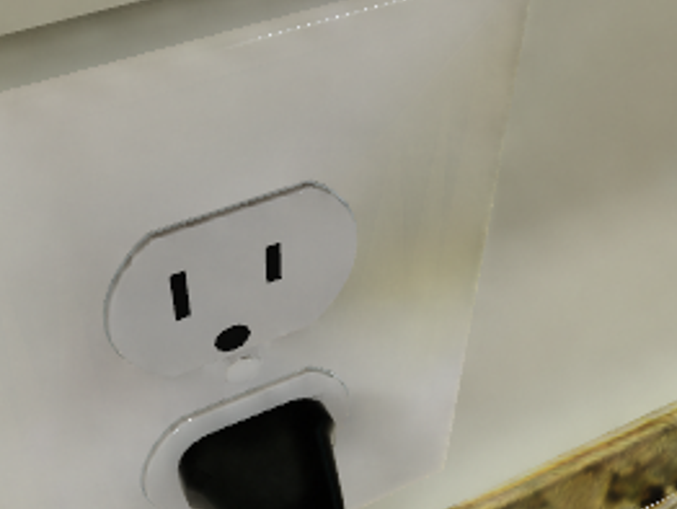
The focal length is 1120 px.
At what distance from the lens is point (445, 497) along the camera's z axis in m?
0.245

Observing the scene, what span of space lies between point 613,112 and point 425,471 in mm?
81

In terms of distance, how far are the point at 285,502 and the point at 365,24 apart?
0.071m

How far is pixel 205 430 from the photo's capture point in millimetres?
165

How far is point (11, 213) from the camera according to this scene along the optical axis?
12.1cm

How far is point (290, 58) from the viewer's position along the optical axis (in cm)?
12.4

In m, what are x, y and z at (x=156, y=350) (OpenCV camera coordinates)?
(-0.023, 0.012, 0.147)

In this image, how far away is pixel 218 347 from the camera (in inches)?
5.99

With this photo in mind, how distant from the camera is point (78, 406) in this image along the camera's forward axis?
149mm

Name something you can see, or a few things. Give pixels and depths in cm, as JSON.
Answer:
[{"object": "wall outlet", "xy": [262, 153], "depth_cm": 13.2}]

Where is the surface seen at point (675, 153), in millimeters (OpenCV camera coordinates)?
(58, -17, 189)

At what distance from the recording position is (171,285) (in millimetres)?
139

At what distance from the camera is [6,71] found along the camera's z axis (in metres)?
0.112
